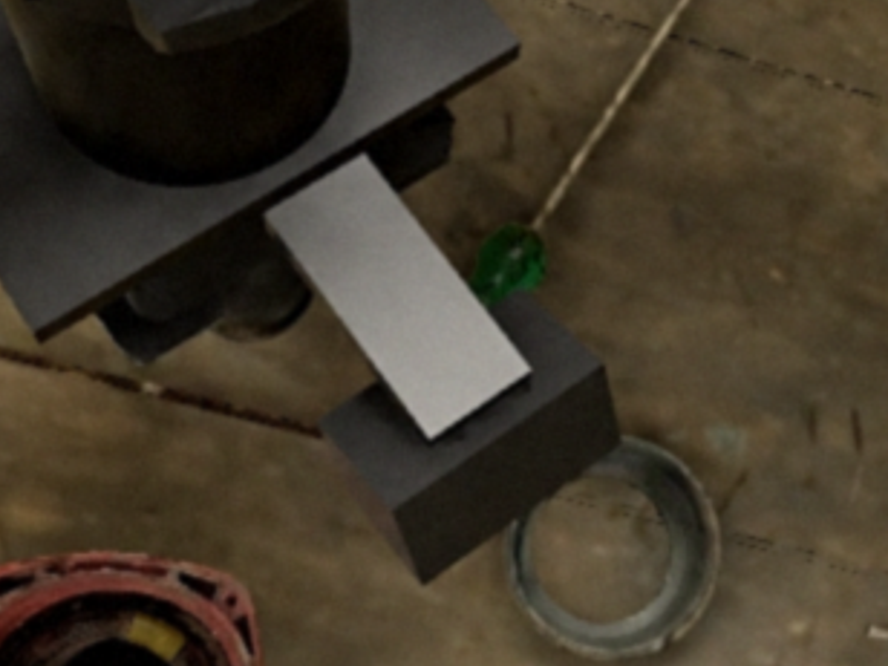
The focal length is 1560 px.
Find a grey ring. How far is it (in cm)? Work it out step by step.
Location: (644, 635)
Endpoints: (535, 628), (706, 493)
Size in the image = sqrt((706 - 535)**2 + (628 - 493)**2) = 218 px
Actual size ~ 6.3 cm
Distance = focal length * actual size / size in the image = 1560 * 6.3 / 218 = 45.1 cm
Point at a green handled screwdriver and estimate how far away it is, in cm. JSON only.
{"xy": [500, 266], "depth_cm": 45.8}
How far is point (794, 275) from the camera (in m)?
0.498
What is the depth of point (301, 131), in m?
0.278
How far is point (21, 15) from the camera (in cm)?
24.0
